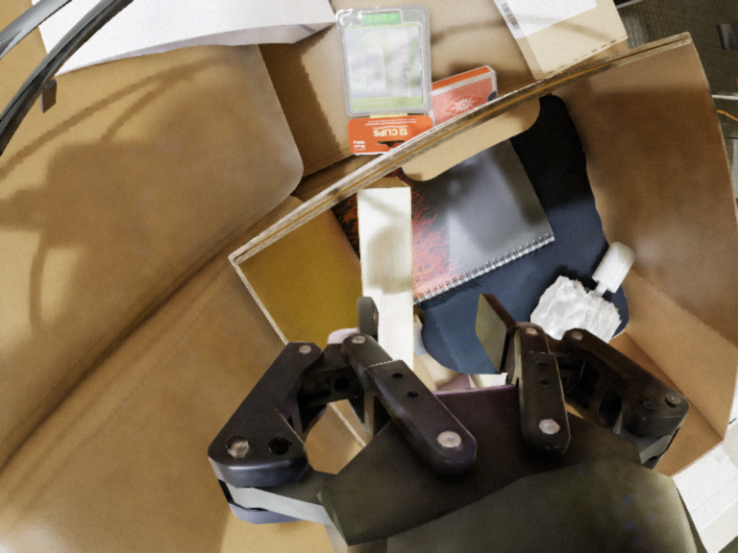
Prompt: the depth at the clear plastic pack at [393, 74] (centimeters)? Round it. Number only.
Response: 34

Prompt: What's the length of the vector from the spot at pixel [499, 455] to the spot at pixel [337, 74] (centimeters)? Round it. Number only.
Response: 39

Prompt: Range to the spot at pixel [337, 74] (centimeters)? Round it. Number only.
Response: 36

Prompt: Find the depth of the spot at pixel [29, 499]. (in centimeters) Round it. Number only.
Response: 7

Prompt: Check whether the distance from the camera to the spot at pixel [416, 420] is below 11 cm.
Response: yes

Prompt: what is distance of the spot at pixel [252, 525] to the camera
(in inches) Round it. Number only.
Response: 6

